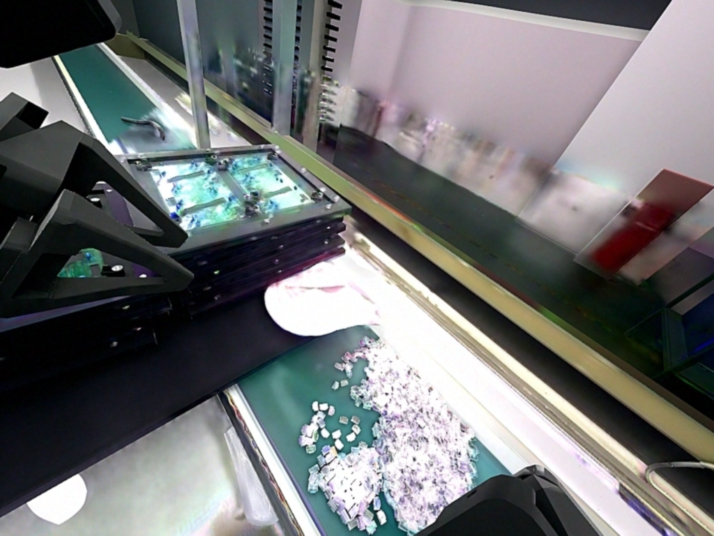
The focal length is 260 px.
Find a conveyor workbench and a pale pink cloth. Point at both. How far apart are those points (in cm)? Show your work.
Conveyor workbench: pixel (305, 520), depth ≈ 24.0 cm
Pale pink cloth: pixel (322, 303), depth ≈ 37.0 cm
Offset across the image ≈ 18.1 cm
Depth offset = 37.0 - 24.0 = 13.0 cm
Distance = √(offset across the image² + depth offset²) = √(18.1² + 13.0²) = 22.3 cm
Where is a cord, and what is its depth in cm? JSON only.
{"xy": [658, 464], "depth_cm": 42.5}
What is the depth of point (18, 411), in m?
0.24
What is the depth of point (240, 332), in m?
0.35
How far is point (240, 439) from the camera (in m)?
0.29
